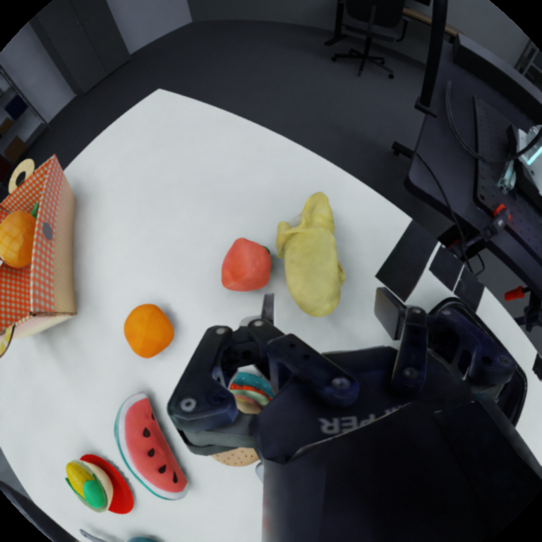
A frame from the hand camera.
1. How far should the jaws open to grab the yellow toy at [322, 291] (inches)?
Approximately 1.9 inches
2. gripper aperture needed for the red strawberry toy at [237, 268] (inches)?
Approximately 1.9 inches
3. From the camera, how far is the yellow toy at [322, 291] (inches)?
Approximately 7.5 inches
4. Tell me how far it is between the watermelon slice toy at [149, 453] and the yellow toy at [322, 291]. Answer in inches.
Approximately 9.6 inches
